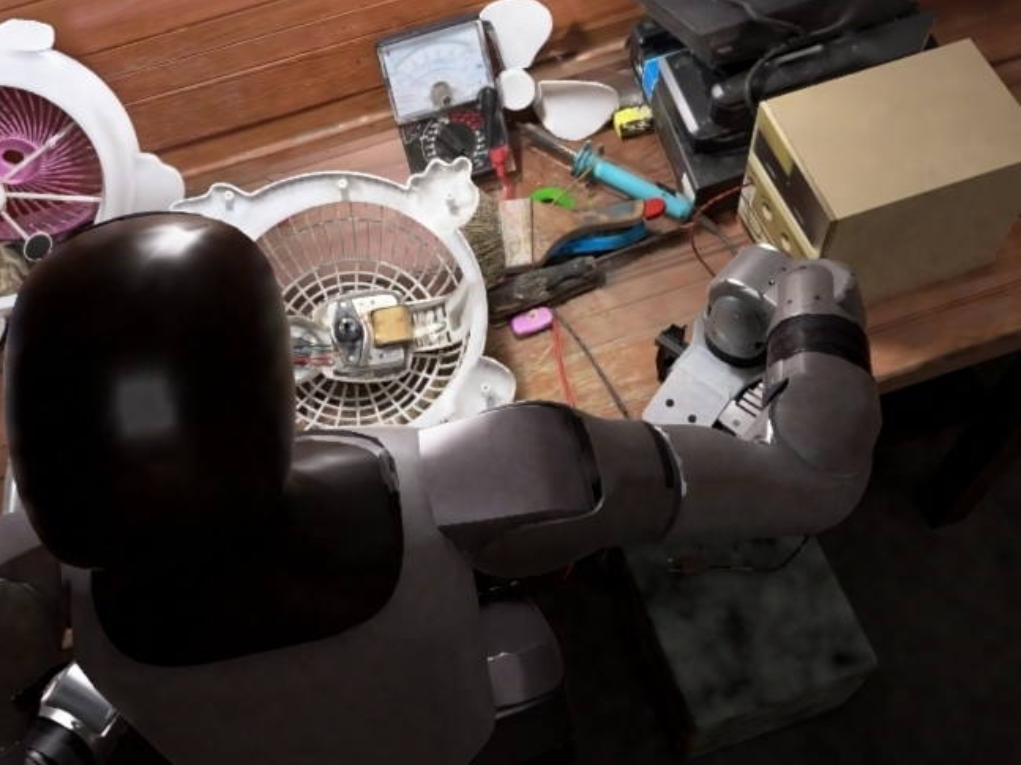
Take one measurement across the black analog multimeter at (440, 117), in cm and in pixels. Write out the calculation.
Physical size: about 10.2 cm
Edges: (397, 128), (501, 103)
Size in pixels = sqrt((501 - 397)^2 + (128 - 103)^2) = 107 px
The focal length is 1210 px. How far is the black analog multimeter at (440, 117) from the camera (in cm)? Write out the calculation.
Distance from the camera = focal length * physical size / size in pixels = 1210 * 10.2 / 107 = 115.3 cm
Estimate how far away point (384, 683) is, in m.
0.621
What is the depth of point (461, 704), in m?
0.672
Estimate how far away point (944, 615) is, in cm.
162.2
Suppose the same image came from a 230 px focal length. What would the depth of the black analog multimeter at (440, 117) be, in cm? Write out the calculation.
Distance from the camera = focal length * physical size / size in pixels = 230 * 10.2 / 107 = 21.9 cm
